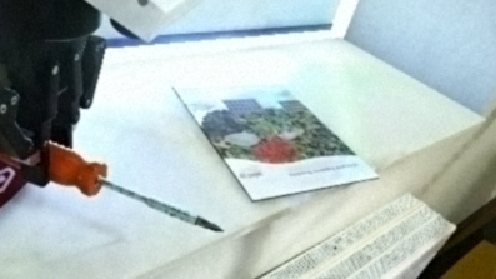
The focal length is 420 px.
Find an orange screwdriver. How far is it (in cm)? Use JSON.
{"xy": [71, 174], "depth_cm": 32.5}
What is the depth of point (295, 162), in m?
0.599
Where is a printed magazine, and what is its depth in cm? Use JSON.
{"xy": [254, 135], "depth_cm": 63.0}
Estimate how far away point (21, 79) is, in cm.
25.6
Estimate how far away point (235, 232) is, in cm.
47.5
